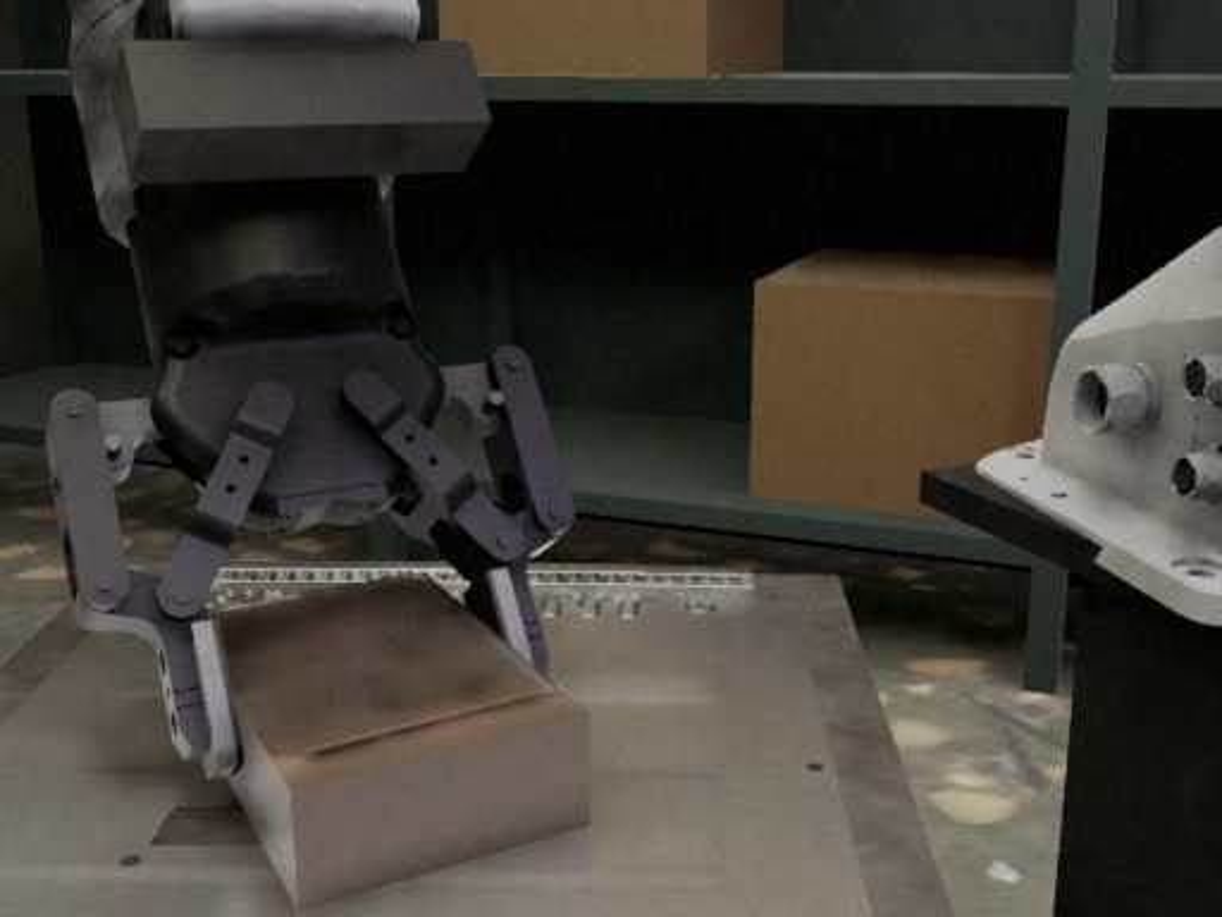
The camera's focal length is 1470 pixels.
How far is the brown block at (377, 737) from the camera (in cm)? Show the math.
True span ≈ 8.3 cm
Endpoints: (243, 761), (577, 703)
Apparent span = √((577 - 243)² + (761 - 703)²) = 339 px
Depth = focal length × true span / apparent span = 1470 × 8.3 / 339 = 36.0 cm
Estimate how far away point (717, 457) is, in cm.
217.6
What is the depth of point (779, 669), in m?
0.464
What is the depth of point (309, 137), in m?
0.369
